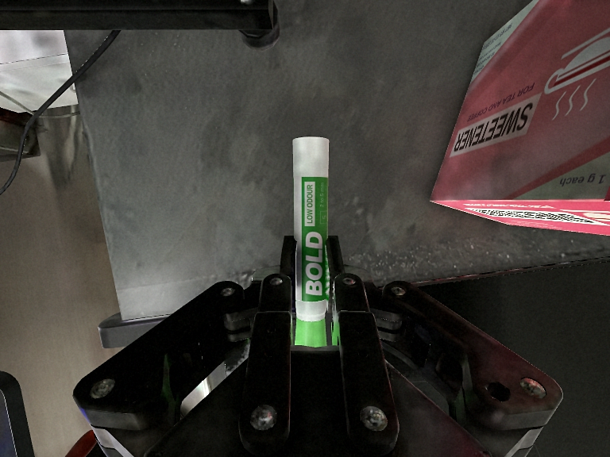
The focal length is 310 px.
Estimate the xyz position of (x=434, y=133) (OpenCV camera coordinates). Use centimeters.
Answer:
(10.0, -7.3, 24.2)

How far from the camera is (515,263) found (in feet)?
0.818

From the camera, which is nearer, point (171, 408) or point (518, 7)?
point (171, 408)

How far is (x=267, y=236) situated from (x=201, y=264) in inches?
2.34

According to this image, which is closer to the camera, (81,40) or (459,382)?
(459,382)

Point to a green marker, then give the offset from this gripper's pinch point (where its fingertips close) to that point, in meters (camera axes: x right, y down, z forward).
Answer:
(304, 209), offset (-0.003, -0.022, -0.016)

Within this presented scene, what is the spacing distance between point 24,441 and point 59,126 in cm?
120.6

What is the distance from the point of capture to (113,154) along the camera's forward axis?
0.249 metres

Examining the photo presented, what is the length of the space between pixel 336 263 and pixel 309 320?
1.52 inches

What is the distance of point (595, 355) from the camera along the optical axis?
249mm

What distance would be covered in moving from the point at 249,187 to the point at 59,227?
1.306 metres

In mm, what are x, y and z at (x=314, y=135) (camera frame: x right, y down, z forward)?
(7, -73, 244)

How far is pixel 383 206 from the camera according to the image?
248 mm

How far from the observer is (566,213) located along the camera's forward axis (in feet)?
0.451

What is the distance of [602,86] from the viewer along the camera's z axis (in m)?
0.113

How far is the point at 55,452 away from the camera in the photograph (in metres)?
1.287

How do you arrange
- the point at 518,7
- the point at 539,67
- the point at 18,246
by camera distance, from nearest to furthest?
the point at 539,67
the point at 518,7
the point at 18,246

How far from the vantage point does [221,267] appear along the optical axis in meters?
0.256
